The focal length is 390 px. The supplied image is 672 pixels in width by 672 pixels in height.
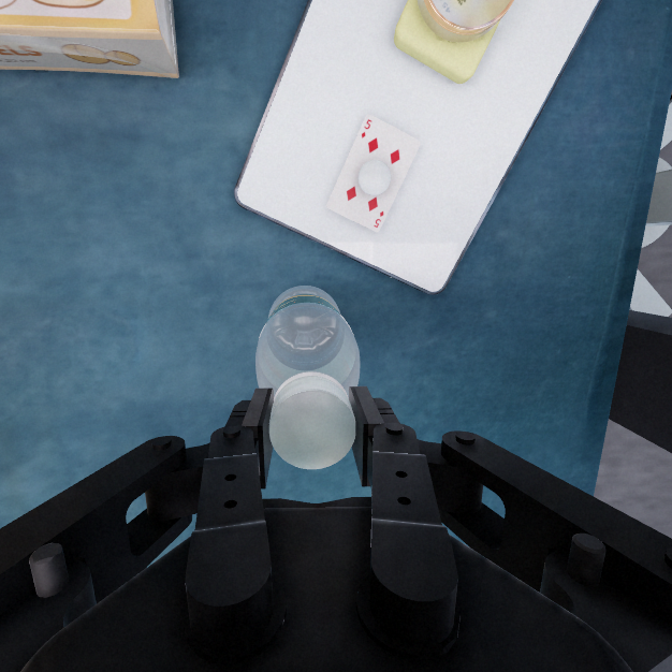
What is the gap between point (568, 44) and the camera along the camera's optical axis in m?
0.355

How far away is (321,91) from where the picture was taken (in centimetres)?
34.3

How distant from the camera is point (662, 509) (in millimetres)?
1373

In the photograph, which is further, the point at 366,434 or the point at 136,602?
the point at 366,434

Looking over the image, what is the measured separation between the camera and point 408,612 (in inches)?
1.98

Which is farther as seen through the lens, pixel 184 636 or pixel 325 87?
pixel 325 87

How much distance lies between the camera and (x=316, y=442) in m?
0.137

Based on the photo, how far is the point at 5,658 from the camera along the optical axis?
0.053m

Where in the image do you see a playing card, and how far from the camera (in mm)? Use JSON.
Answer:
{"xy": [370, 136], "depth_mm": 350}

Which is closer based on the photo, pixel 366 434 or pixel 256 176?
pixel 366 434

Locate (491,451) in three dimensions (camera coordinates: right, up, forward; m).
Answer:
(0.040, -0.030, 0.103)

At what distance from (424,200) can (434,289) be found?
0.275ft

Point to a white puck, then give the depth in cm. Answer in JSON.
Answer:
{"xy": [374, 184], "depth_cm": 34.9}

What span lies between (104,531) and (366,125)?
36.0 cm

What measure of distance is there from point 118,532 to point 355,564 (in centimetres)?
5.4

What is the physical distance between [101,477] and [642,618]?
108 mm

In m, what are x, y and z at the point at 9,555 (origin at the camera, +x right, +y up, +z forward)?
(-0.058, -0.039, 0.063)

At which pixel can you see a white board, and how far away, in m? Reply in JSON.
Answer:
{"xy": [476, 128], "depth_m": 0.362}

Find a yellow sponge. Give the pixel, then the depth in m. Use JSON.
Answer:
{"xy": [449, 55], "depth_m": 0.327}

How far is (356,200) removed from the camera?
0.361 m

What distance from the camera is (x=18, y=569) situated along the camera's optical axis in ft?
0.203
